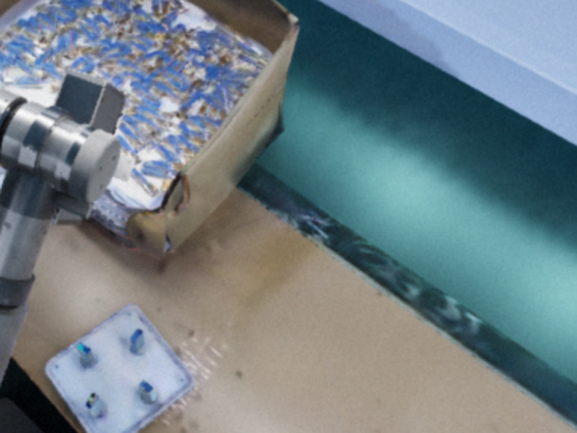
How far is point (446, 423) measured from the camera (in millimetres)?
898

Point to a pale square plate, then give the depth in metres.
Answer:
(124, 353), 0.897 metres

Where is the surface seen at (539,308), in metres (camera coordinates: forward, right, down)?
(1.004, 0.346, 0.126)

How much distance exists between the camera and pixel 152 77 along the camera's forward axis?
947mm

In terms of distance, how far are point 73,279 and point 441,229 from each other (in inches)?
21.24

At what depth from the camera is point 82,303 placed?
0.94 metres

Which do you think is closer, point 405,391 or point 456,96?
point 405,391

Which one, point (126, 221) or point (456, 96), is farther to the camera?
point (456, 96)

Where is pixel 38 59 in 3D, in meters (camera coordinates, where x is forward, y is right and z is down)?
(0.948, -0.351, -0.220)

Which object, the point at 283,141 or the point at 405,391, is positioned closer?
the point at 405,391

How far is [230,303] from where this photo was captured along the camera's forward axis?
3.133ft

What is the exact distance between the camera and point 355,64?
47.56 inches

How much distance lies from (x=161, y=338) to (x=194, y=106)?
0.31 m

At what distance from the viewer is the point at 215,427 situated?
870 mm

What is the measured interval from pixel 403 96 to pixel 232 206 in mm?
362

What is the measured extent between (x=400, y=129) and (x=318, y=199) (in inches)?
7.57

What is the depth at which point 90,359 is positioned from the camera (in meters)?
0.87

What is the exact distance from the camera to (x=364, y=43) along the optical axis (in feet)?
4.05
